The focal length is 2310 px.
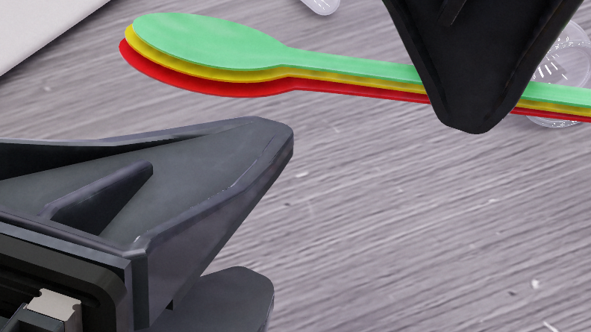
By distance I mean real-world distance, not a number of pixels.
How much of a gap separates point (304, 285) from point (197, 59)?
196 millimetres

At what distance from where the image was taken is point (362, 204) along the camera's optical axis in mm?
770

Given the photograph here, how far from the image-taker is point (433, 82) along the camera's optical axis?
541 millimetres

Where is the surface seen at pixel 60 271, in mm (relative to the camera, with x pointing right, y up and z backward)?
(-46, -21, -451)

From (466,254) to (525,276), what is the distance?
0.82 inches

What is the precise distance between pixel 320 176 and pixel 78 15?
0.375ft

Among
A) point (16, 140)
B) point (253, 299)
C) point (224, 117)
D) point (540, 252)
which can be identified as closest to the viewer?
point (16, 140)

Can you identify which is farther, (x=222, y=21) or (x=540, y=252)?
(x=540, y=252)

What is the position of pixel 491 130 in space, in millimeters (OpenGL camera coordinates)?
(68, 12, -800)

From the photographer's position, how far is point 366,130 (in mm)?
799

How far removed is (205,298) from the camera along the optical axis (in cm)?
54.6

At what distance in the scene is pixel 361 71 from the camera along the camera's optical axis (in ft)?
1.820

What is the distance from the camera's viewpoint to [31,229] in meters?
0.463

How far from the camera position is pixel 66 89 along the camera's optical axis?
813mm

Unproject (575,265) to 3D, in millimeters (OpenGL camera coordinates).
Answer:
(91, -32, -749)

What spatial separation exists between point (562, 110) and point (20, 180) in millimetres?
133

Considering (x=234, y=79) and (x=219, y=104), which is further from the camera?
(x=219, y=104)

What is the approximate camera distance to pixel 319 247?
2.472 feet

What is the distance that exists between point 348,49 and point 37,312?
0.397 metres

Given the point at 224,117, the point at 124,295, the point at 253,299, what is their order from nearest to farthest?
the point at 124,295 → the point at 253,299 → the point at 224,117

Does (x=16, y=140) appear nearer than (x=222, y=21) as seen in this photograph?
Yes

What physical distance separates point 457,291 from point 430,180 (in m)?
0.054

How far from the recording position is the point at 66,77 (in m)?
0.818
